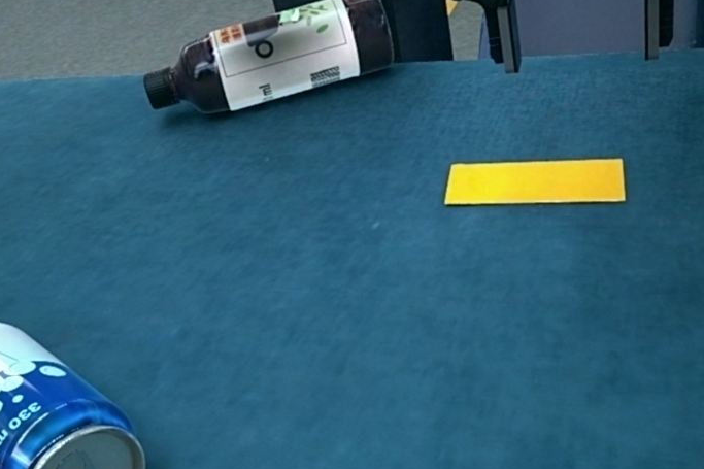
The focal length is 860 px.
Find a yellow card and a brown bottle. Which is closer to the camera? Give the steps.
Yellow card: pixel (464, 177), depth ≈ 53.9 cm
Brown bottle: pixel (293, 42), depth ≈ 65.5 cm
Comparison: 53.9 < 65.5
Closer: yellow card
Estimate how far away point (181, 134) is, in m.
0.678
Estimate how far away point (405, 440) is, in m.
0.378
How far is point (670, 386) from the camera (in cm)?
37.4
